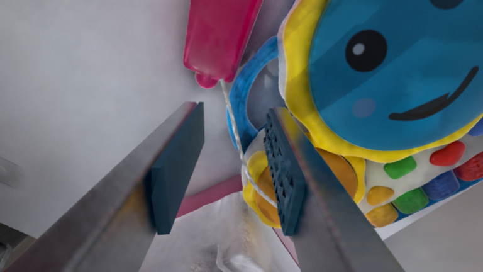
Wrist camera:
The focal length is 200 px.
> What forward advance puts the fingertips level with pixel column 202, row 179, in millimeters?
~62mm
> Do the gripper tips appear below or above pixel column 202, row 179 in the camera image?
above
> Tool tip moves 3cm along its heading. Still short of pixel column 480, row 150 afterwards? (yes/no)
no
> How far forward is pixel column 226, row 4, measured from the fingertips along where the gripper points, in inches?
~1.4in
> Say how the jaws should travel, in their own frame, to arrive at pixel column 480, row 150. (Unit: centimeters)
right by 14.1cm, then down by 2.1cm, then forward by 1.5cm
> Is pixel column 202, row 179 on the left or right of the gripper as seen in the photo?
left
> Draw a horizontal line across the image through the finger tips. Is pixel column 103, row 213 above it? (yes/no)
no
